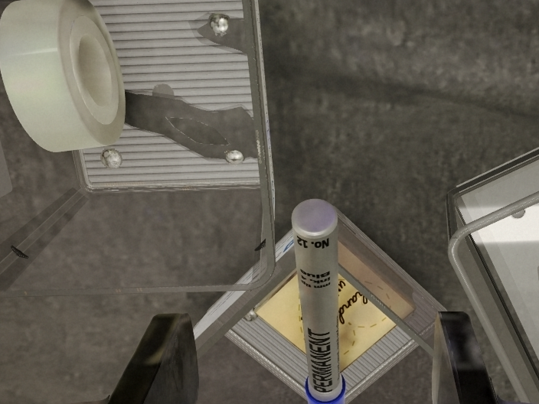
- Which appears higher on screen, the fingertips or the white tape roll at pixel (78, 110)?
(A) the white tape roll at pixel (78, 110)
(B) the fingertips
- A
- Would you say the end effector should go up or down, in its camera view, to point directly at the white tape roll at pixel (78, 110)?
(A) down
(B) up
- B
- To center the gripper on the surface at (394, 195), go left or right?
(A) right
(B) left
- A
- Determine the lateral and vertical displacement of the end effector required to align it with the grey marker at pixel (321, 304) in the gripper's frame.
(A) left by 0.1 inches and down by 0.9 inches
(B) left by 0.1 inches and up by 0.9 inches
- A
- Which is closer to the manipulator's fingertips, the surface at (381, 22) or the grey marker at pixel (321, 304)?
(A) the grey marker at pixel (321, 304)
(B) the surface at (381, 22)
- A
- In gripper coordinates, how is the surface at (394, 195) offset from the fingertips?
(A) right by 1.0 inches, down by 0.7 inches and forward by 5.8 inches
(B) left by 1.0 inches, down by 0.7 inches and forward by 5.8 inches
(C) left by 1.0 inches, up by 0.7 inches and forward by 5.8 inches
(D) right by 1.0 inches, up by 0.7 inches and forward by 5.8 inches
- A
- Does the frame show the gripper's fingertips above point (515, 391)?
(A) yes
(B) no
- A
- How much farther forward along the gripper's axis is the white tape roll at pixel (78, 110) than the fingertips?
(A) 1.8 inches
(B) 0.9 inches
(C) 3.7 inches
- C
